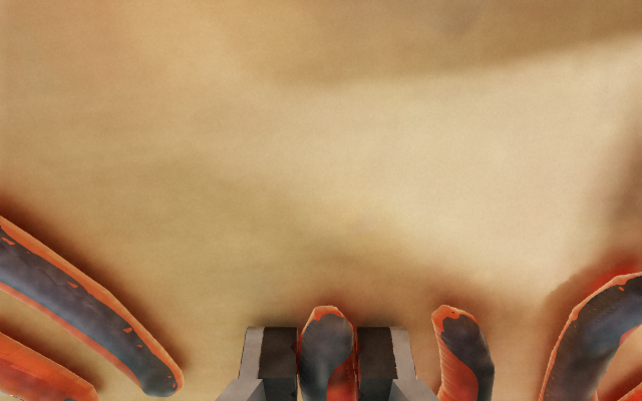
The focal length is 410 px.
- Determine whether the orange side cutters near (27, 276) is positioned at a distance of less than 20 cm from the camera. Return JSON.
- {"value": true}
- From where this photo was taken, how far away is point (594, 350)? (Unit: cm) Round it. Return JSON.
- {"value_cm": 11}
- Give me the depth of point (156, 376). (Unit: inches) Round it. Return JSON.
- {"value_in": 5}
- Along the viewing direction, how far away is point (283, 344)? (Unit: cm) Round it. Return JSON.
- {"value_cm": 11}
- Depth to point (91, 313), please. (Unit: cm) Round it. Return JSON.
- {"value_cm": 10}
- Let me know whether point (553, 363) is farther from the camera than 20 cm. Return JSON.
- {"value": false}
